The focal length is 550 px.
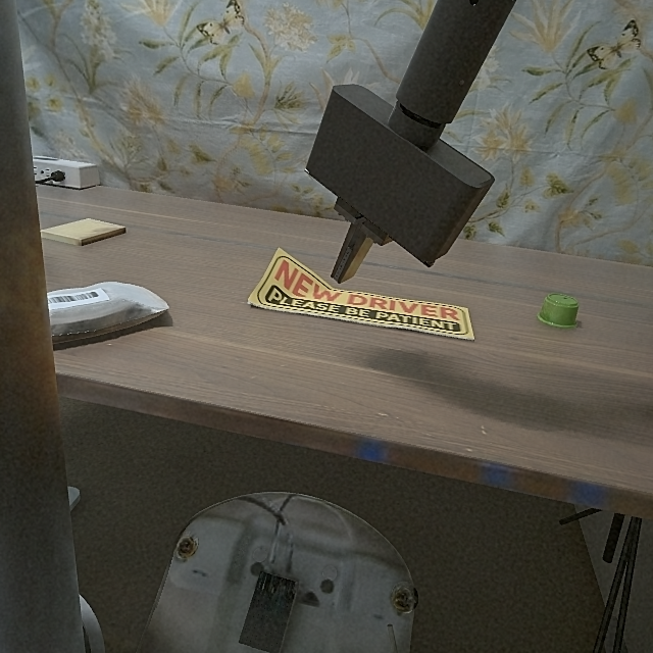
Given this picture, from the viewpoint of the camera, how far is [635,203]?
1044 millimetres

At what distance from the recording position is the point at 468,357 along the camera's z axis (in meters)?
0.600

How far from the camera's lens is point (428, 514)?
5.351 ft

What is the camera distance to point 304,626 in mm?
1172

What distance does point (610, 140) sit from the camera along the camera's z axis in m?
1.009

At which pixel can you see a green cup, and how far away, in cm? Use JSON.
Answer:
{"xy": [562, 309], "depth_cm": 70.1}

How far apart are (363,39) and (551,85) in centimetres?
34.5

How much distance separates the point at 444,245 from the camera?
44.0 centimetres

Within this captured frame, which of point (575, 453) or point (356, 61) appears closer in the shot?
point (575, 453)

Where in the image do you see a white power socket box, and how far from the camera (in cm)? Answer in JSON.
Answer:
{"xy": [84, 174], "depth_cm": 114.5}

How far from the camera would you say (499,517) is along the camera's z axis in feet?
5.414

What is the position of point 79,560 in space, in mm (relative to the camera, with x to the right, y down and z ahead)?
(-607, 574, 1358)

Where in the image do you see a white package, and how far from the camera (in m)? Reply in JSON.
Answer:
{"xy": [99, 315], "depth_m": 0.546}

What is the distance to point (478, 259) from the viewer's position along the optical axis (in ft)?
3.177

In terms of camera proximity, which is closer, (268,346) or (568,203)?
(268,346)

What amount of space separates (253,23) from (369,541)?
1077 mm

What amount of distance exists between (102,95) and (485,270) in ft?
2.641

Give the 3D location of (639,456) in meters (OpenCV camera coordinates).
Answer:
(0.259, 0.108, 0.459)

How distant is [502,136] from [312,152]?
2.235ft

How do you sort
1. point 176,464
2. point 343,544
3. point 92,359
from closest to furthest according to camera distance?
1. point 92,359
2. point 343,544
3. point 176,464
